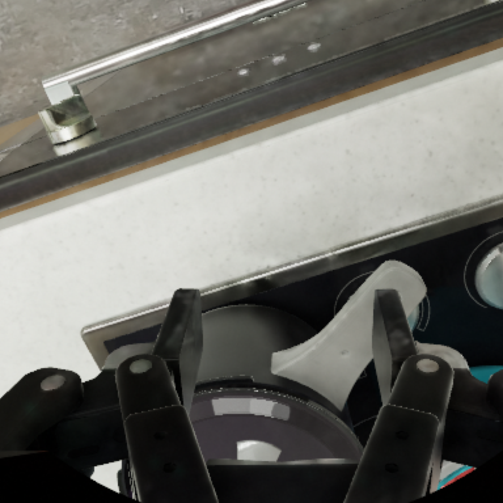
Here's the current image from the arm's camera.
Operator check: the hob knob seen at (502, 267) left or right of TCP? right
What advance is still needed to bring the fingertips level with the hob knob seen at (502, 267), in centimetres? about 13.8 cm
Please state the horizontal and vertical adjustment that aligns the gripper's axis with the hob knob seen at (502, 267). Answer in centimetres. right 11.4 cm; down 5.4 cm
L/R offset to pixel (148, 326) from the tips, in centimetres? left 8.0 cm
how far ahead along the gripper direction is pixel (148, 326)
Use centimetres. about 14.3 cm
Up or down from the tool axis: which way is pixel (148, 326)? down
